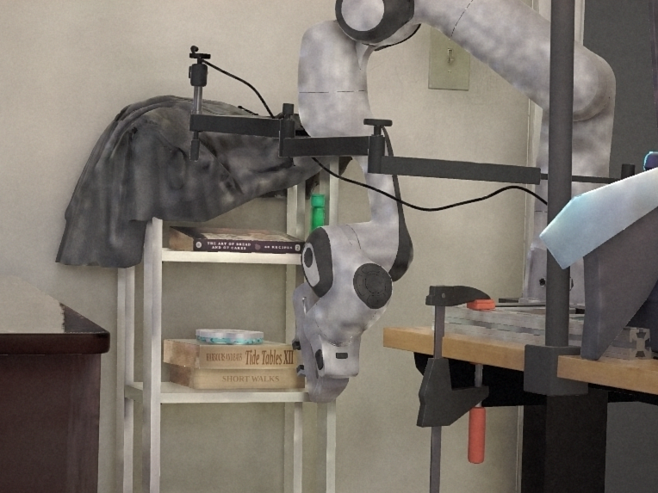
is the pale slab at [636, 196] further away than 4 meters from cam
Answer yes or no.
no
From this vantage point, how far off is the tan book at [201, 355], in meters? Round it. Number only.
3.0
What's the distance to the green shampoo bottle at [317, 200] from the camera position, in meters? Round it. Number only.
3.0
Is the spot at [144, 474] more than 1 meter from where the picture was taken? Answer yes or no.
yes
